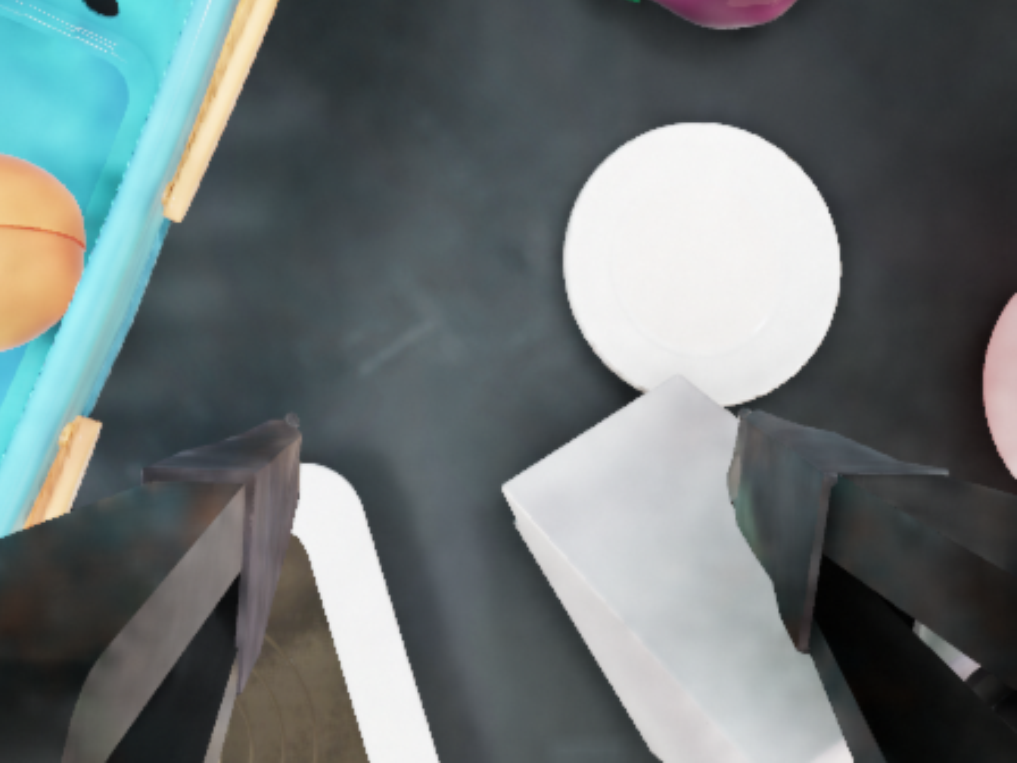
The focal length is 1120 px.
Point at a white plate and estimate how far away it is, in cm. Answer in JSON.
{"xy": [668, 284], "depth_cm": 39.6}
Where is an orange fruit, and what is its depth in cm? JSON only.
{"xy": [1, 300], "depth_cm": 31.6}
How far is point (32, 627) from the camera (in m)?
0.080
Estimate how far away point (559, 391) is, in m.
0.392
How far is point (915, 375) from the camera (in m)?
0.410
